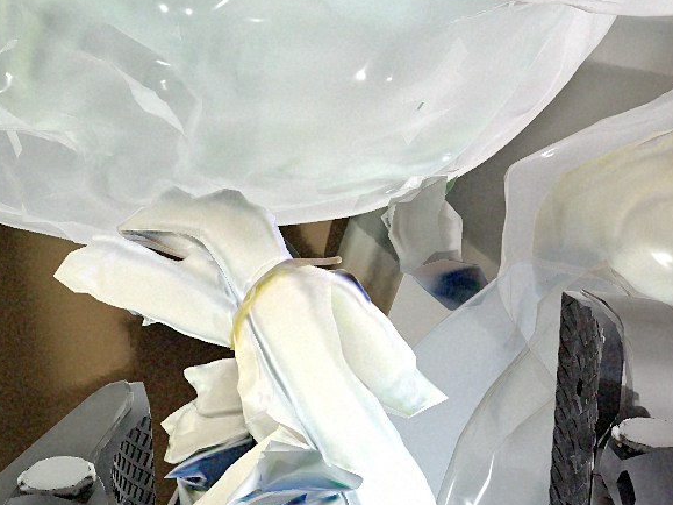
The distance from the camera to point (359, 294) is twelve inches.
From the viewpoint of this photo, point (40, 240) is sixteen inches away.
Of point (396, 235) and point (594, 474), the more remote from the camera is point (396, 235).
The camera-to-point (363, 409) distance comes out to eleven inches.
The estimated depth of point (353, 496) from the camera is eleven inches.
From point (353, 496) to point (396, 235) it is four inches.
